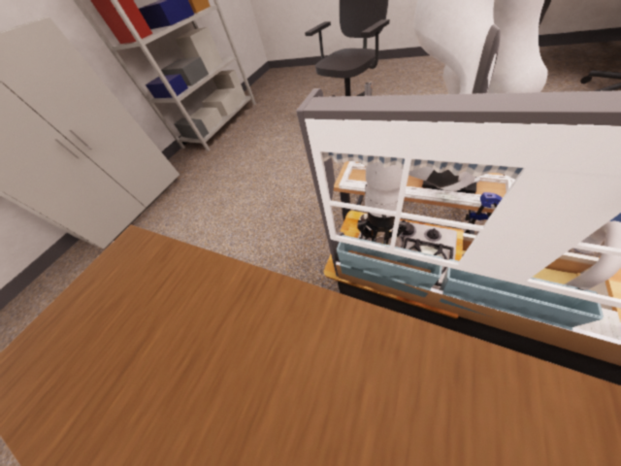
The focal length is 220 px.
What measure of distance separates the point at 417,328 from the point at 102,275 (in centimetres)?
78.2

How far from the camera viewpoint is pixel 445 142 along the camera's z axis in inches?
10.16

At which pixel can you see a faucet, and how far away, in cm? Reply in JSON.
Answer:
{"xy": [606, 267], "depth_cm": 38.2}

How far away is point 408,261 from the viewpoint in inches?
22.30

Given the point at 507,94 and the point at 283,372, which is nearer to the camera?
the point at 507,94

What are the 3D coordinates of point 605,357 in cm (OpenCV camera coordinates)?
(62.9, 26.6, 47.5)

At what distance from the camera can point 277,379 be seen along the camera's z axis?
38.0cm

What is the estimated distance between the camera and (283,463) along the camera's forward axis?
317 mm

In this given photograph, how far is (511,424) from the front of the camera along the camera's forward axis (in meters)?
0.296

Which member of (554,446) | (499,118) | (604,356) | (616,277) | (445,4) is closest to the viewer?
(499,118)

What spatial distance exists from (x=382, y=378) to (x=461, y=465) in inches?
4.86

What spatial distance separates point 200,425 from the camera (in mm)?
362

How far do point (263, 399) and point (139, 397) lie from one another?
0.239 m

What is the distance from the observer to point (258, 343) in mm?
420

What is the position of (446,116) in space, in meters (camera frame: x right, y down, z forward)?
(0.145, -0.123, 0.237)

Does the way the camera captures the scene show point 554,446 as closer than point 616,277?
Yes

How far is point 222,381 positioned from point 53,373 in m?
0.388

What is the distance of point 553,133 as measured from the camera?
21.3 centimetres
